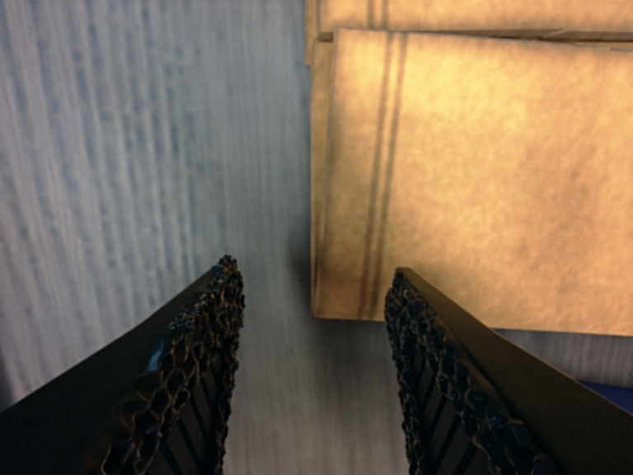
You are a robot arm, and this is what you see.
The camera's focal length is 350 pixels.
### How far from pixel (410, 429) is pixel (126, 129)?
(1) 5.8 cm (2) 11.6 cm
2

### Is pixel (447, 434) nearer the camera than pixel (126, 129), or is it the reverse?
(1) pixel (126, 129) (2) pixel (447, 434)
2

### Say the depth of pixel (410, 429).
(1) 16.5 cm (2) 24.1 cm (3) 7.7 cm (4) 11.3 cm
3

### Estimate depth: pixel (276, 127).
(1) 37.3 cm (2) 11.1 cm (3) 20.4 cm (4) 68.2 cm
2

